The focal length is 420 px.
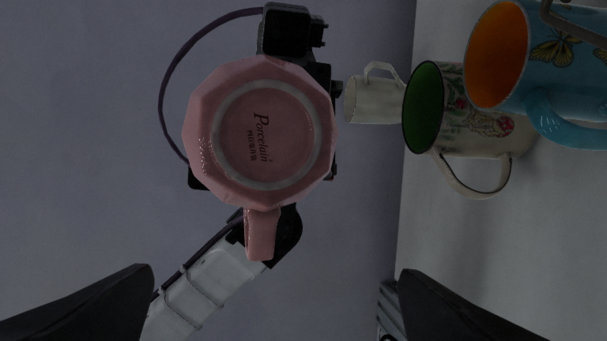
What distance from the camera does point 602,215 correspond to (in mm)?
357

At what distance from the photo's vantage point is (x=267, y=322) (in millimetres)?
842

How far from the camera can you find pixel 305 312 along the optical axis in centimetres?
85.1

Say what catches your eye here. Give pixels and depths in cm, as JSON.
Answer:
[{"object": "cream cup", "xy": [373, 95], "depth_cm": 70.0}, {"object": "pink cup", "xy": [235, 129], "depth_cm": 17.9}]

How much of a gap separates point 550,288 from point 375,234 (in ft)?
1.50

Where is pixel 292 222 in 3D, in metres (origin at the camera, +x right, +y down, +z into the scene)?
(-0.012, 0.053, 0.432)

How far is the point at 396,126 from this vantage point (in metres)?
0.84

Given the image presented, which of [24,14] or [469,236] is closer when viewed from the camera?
[469,236]

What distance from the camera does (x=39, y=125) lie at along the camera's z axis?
29.29 inches

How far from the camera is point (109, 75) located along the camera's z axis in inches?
29.62

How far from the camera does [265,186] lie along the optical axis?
182mm

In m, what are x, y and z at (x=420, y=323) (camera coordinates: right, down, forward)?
(0.036, 0.046, 0.128)

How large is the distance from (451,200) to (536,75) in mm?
330

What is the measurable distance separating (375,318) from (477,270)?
39.5cm

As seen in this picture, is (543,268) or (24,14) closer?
(543,268)

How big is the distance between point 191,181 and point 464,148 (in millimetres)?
284

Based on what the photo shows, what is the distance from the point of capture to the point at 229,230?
1.461 ft

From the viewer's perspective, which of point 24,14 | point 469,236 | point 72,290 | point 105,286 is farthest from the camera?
point 72,290
